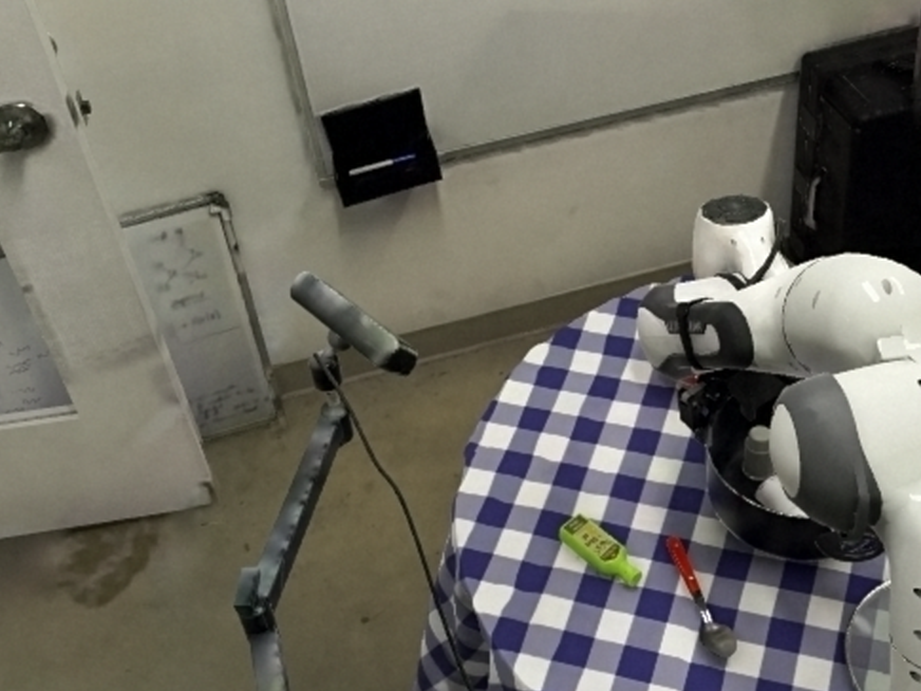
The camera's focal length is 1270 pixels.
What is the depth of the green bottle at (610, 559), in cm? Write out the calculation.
Real span ≈ 12.3 cm
Edge pixels: (566, 523), (639, 582)
Span in pixels = √((639 − 566)² + (582 − 523)²) = 94 px
Distance from the camera = focal length × real span ÷ span in pixels = 1270 × 12.3 ÷ 94 = 166.2 cm
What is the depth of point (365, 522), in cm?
267.5
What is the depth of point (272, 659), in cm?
100.1
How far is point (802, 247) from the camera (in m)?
2.963
